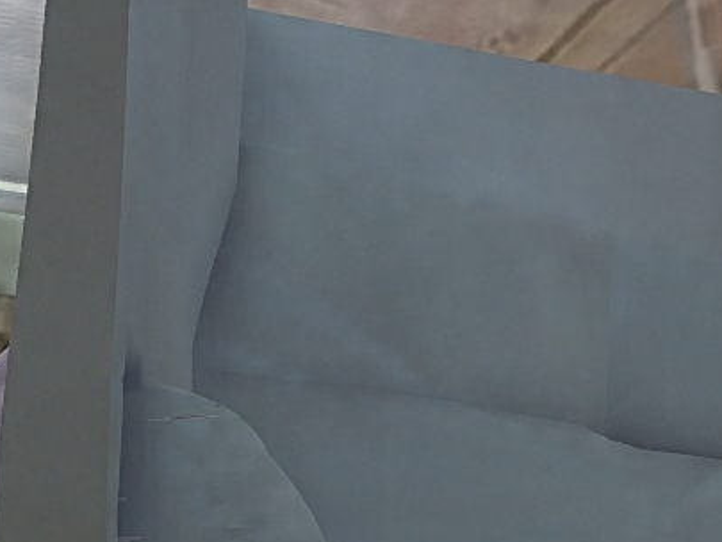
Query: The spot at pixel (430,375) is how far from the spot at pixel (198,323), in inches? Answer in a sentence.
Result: The distance of the spot at pixel (198,323) from the spot at pixel (430,375) is about 1.3 in.
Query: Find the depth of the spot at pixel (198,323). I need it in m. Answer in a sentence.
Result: The z-distance from the camera to the spot at pixel (198,323) is 0.139 m.
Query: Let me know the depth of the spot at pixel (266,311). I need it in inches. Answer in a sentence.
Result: The spot at pixel (266,311) appears at a camera distance of 5.6 in.
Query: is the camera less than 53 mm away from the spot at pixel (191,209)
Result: No
